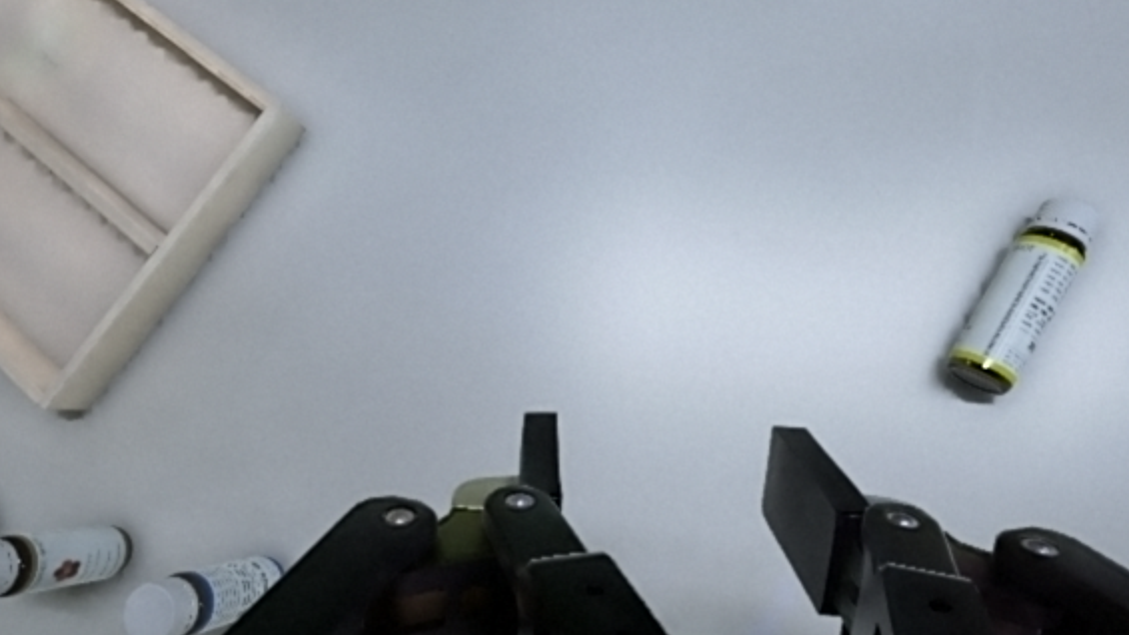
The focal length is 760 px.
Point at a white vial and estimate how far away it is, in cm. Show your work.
Location: (1026, 266)
Opposite edges: (972, 387), (1060, 232)
Size in the image = √((1060 − 972)² + (387 − 232)²) = 178 px
Actual size ≈ 6.6 cm
Distance from the camera = focal length × actual size / size in the image = 760 × 6.6 / 178 = 28.2 cm
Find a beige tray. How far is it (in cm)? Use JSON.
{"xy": [4, 26], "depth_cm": 43.8}
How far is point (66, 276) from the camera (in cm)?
39.8
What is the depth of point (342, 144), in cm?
38.3
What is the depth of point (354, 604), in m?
0.096
